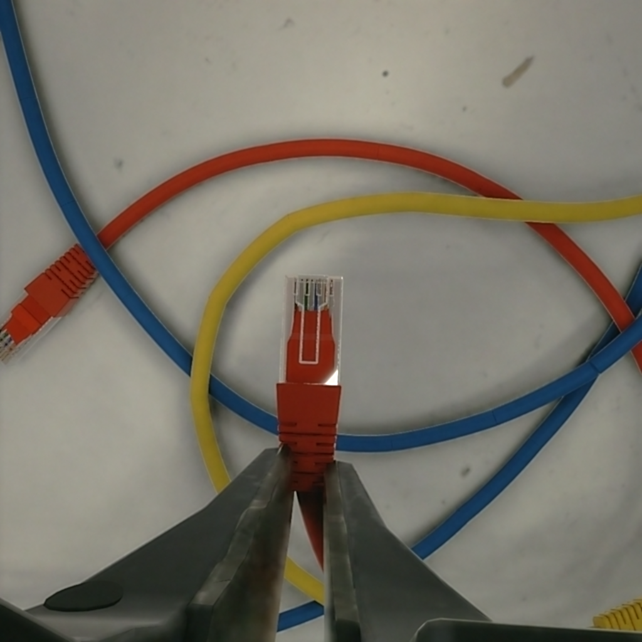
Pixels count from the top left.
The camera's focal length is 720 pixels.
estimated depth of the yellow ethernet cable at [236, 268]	7.8 inches.
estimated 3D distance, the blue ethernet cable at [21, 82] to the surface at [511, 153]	5.8 inches.
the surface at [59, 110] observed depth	8.7 inches.
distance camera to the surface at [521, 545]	9.2 inches.
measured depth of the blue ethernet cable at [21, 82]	8.3 inches.
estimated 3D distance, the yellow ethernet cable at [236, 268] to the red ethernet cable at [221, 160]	1.5 inches.
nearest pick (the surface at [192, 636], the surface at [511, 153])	The surface at [192, 636].
